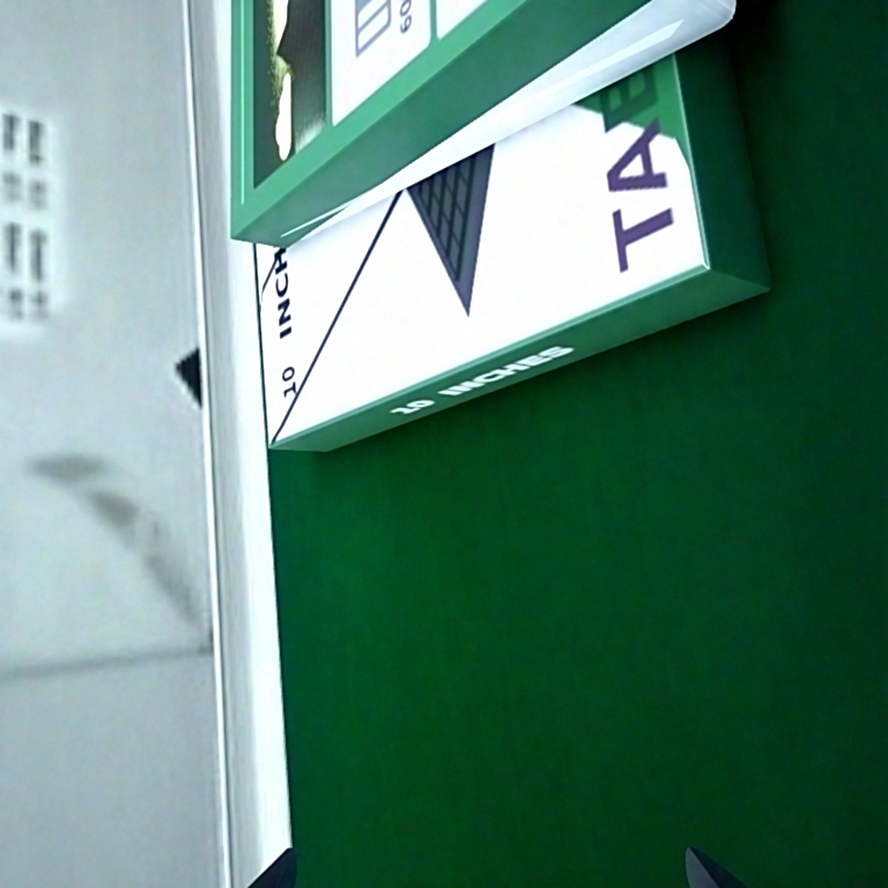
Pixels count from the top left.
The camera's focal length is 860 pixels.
Depth aside, aligning with the box lid at pixel (565,207) needs a move of 33 millimetres to the right and 160 millimetres up.
Depth aside, aligning with pixel (631,75) needs a move of 52 millimetres to the right and 200 millimetres up.
Depth aside, aligning with pixel (253,348) needs a move of 132 millimetres to the left and 110 millimetres up.
The z-distance from the camera to the box lid at pixel (565,207) is 304 millimetres.
